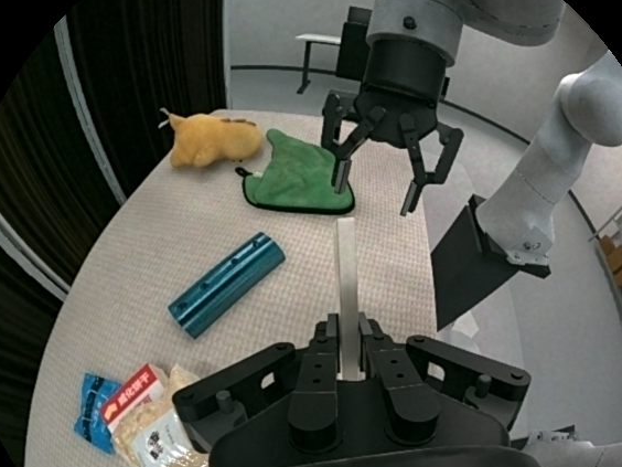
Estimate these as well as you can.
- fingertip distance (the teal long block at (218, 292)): 205 millimeters
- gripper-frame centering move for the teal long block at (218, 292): left 149 millimeters and down 15 millimeters
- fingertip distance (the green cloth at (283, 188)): 335 millimeters
